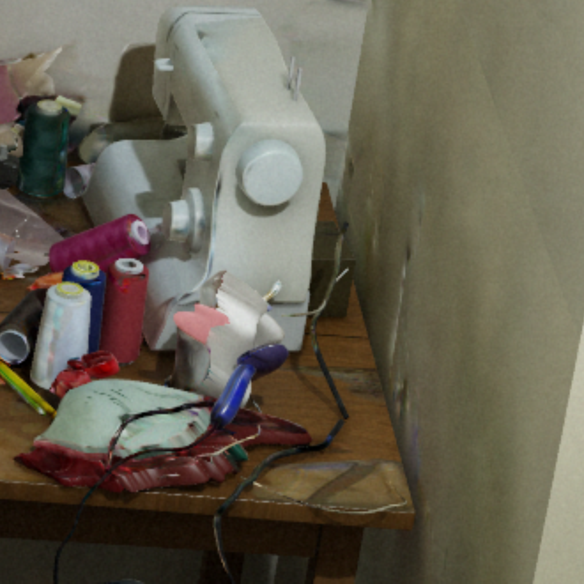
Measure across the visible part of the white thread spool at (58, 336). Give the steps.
Physical span: about 5.3 cm
Edge pixels: (39, 332), (88, 342)
Span in pixels = sqrt((88 - 39)^2 + (342 - 332)^2) = 50 px
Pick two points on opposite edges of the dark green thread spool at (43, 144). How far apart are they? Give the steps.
Physical span: about 11.2 cm
Edge pixels: (39, 196), (47, 99)
Span in pixels = sqrt((47 - 39)^2 + (196 - 99)^2) = 97 px
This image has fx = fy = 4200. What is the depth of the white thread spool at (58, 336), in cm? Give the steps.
Distance from the camera = focal length * physical span / span in pixels = 4200 * 5.3 / 50 = 445.2 cm
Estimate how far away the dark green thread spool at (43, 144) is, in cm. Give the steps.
Distance from the camera = focal length * physical span / span in pixels = 4200 * 11.2 / 97 = 484.9 cm
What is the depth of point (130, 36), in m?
4.928
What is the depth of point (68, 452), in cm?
430.7
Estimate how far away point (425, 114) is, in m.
4.554
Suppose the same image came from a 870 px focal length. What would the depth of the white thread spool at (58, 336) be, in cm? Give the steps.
Distance from the camera = focal length * physical span / span in pixels = 870 * 5.3 / 50 = 92.2 cm
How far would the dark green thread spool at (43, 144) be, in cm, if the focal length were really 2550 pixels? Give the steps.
Distance from the camera = focal length * physical span / span in pixels = 2550 * 11.2 / 97 = 294.4 cm
